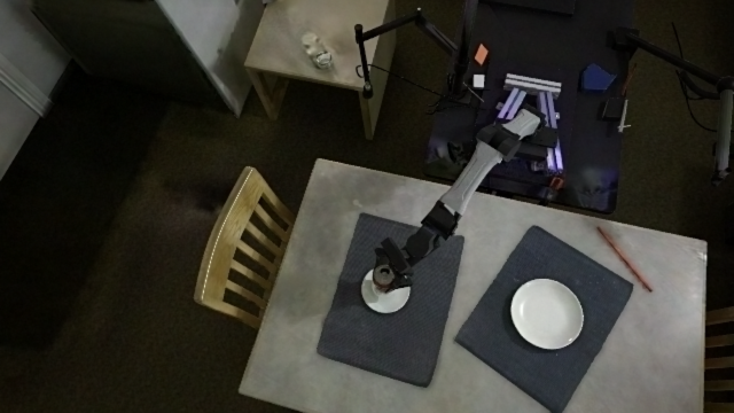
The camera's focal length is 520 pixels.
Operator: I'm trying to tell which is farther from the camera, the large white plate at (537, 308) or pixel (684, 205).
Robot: pixel (684, 205)
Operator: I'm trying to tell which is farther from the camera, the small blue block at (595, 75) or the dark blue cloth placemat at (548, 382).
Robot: small blue block
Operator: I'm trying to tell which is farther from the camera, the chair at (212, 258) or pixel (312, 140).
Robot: pixel (312, 140)
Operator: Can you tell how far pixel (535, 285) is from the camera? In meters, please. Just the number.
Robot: 1.48
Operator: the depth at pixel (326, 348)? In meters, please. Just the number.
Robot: 1.46
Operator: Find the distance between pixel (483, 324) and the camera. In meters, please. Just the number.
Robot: 1.46
